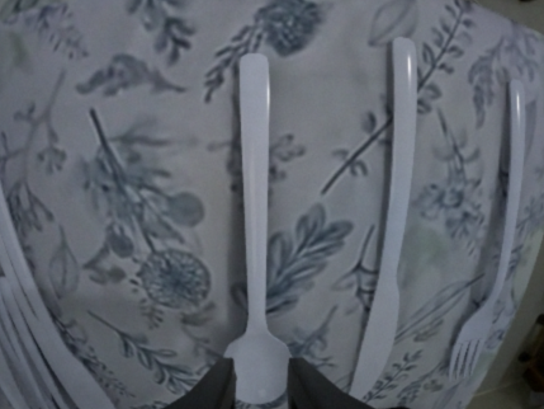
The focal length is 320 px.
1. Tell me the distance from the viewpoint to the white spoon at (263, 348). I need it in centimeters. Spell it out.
thirteen centimetres
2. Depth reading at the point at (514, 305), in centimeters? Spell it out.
fourteen centimetres
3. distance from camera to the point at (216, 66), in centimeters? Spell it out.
ten centimetres
